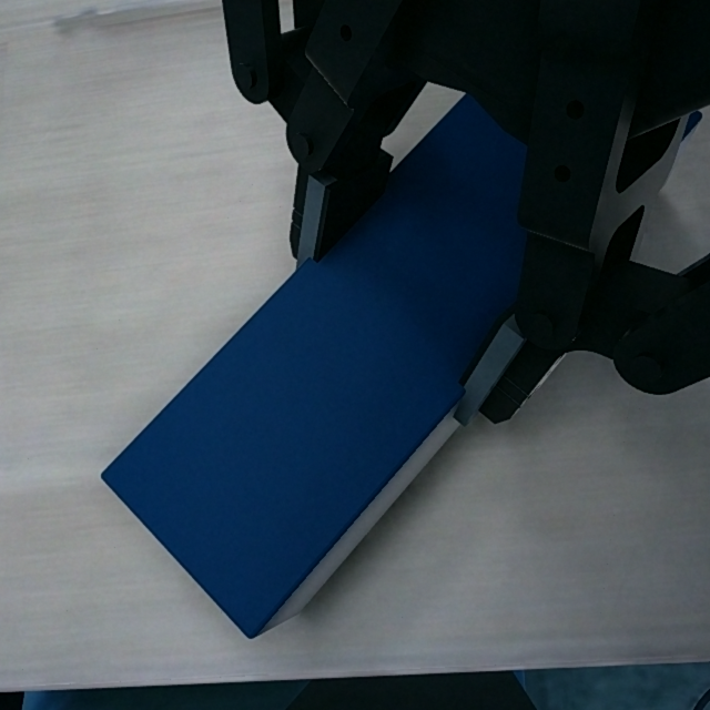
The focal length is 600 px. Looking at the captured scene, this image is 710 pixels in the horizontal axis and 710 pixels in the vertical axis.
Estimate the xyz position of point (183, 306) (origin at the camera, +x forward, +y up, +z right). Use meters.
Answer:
(0.189, 0.015, -0.054)

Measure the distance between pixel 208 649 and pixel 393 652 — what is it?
0.159 ft

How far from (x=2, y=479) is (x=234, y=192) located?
0.113 metres

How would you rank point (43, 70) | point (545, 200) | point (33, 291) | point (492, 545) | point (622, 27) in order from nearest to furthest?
point (622, 27)
point (545, 200)
point (492, 545)
point (33, 291)
point (43, 70)

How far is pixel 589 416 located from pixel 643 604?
48 mm

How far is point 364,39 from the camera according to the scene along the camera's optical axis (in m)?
0.097

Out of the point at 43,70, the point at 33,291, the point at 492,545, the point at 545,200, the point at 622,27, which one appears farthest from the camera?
the point at 43,70

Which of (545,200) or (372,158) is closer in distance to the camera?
(545,200)

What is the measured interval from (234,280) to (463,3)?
117mm

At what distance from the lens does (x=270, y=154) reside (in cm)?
20.2

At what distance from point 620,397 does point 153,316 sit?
14.0 centimetres

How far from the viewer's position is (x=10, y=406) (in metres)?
0.186

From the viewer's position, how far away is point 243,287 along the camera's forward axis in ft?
0.618

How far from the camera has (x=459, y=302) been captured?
0.141m

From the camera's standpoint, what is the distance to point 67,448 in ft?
0.589

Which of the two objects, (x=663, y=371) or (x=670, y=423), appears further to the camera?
(x=670, y=423)

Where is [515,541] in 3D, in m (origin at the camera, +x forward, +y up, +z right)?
(0.157, -0.049, 0.042)

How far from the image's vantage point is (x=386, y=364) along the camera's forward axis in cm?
13.9

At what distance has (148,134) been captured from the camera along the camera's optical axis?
8.29 inches

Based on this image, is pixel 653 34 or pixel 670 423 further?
pixel 670 423

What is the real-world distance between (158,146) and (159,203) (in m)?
0.023

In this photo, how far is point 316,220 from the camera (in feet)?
0.458

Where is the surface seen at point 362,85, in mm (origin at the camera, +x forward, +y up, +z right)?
(106, 47, 1)
